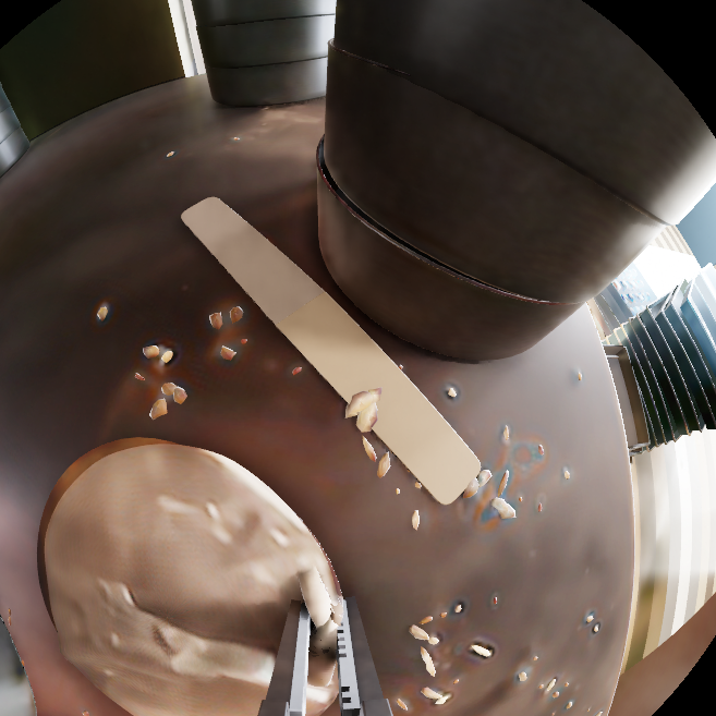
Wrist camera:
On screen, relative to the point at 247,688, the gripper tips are higher.
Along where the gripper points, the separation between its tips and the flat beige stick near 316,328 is 36 mm.
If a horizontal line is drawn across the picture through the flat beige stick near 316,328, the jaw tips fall below it.
